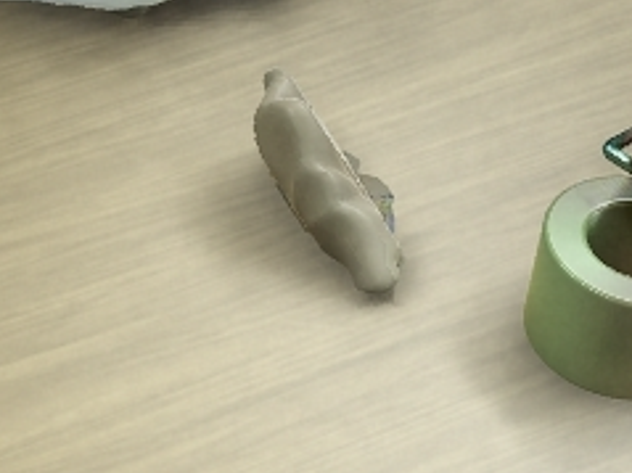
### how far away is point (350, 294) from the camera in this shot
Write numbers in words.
seven feet

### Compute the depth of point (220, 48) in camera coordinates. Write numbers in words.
eight feet

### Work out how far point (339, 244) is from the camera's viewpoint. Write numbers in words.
seven feet

